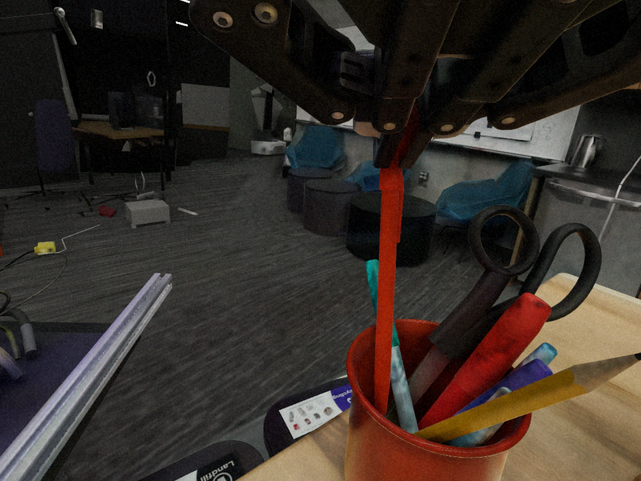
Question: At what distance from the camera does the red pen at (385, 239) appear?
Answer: The red pen at (385, 239) has a depth from the camera of 16.6 cm.

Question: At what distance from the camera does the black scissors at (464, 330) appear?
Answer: The black scissors at (464, 330) has a depth from the camera of 20.2 cm.

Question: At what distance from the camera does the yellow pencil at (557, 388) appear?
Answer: The yellow pencil at (557, 388) has a depth from the camera of 11.1 cm.

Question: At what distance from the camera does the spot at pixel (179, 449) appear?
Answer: The spot at pixel (179, 449) has a depth from the camera of 130.1 cm.

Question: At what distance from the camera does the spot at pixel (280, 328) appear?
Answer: The spot at pixel (280, 328) has a depth from the camera of 195.8 cm.

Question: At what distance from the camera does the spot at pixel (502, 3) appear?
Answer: The spot at pixel (502, 3) has a depth from the camera of 7.2 cm.

